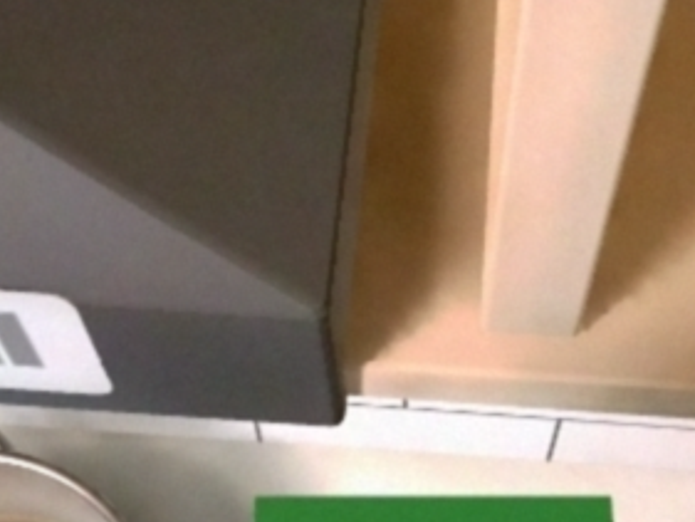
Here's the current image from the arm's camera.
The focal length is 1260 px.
The range from the camera to the spot at column 278, row 362 is 0.143 m.
Judging by eye, the spot at column 97, row 451 is 0.431 m from the camera.
Looking through the camera, the spot at column 545, row 451 is about 0.416 m away.
Relative to the camera, the spot at column 154, row 23 sits at a depth of 0.143 m.
The z-distance from the camera to the spot at column 379, row 97 is 0.172 m.
distance from the spot at column 379, row 97 to the spot at column 656, row 97 is roughly 0.038 m
